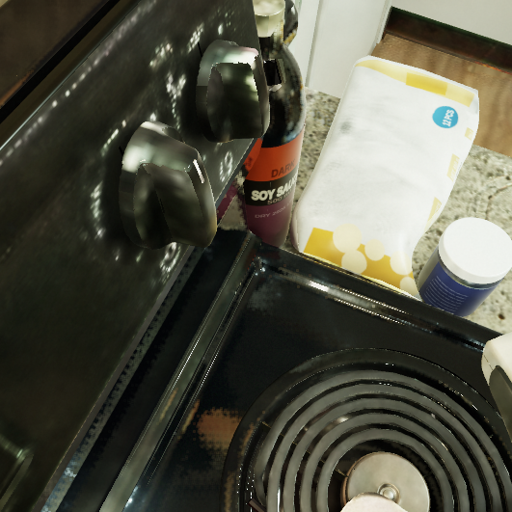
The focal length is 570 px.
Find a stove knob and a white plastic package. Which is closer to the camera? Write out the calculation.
Stove knob: pixel (177, 211), depth: about 25.0 cm
White plastic package: pixel (368, 195), depth: about 54.4 cm
Compare the depths: 25.0 < 54.4
Closer: stove knob
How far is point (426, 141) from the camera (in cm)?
61.2
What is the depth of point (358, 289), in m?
0.497
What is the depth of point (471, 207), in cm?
64.4
